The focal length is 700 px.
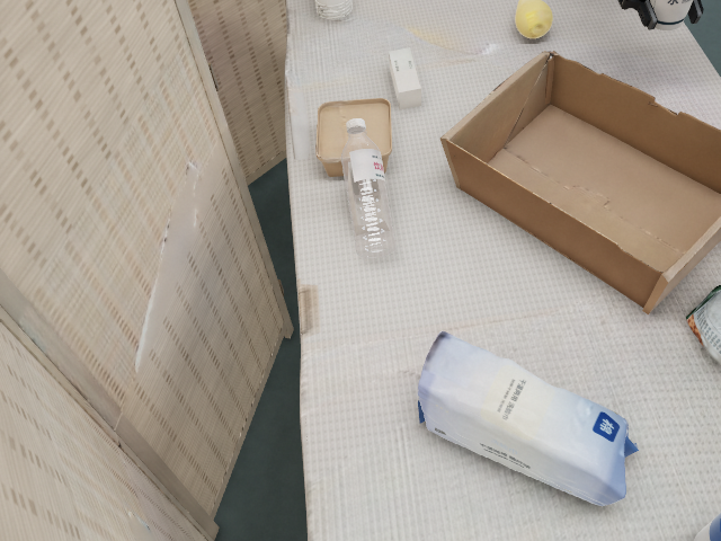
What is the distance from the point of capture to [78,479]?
71.6 centimetres

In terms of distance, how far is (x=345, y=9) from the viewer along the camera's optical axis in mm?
1353

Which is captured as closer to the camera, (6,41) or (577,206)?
(6,41)

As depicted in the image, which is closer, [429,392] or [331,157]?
[429,392]

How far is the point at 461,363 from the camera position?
0.793 metres

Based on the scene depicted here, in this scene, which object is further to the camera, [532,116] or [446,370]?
[532,116]

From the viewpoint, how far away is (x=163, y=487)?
4.027 feet

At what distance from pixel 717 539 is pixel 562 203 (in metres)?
0.512

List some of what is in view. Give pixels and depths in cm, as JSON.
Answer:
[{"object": "clear plastic bottle", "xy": [371, 238], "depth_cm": 97.1}, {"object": "yellow fruit", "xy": [532, 15], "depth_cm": 122.4}, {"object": "cardboard box", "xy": [522, 143], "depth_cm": 112.2}]

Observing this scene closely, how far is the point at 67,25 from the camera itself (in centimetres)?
81.2

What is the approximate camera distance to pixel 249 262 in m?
1.457

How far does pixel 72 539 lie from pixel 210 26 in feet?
4.300

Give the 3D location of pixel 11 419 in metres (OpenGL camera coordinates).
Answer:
(-0.303, -0.130, -0.610)

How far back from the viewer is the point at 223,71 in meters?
1.746

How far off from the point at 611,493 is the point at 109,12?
0.814 m

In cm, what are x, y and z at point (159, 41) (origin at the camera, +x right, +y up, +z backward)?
(-28.6, 32.6, -100.1)

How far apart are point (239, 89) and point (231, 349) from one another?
2.412 feet

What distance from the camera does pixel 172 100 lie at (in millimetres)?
1063
